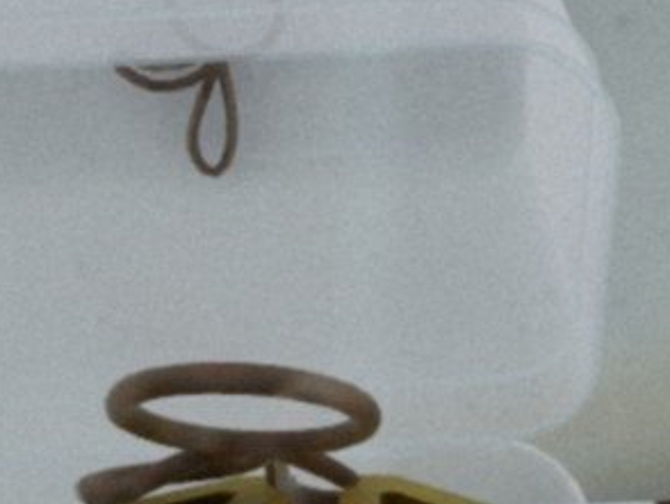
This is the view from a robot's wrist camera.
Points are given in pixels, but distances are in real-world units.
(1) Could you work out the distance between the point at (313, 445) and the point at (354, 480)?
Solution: 1.5 cm
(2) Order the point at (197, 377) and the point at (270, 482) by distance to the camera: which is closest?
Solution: The point at (197, 377)
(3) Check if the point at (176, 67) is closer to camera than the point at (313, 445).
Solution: No
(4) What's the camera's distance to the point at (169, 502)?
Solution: 8.5 cm
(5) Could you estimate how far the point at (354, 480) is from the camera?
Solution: 8.8 cm
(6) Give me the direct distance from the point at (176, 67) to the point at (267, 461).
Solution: 9.7 cm
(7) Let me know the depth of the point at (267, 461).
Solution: 7.8 cm
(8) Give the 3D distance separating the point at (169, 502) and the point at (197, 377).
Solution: 3.0 cm
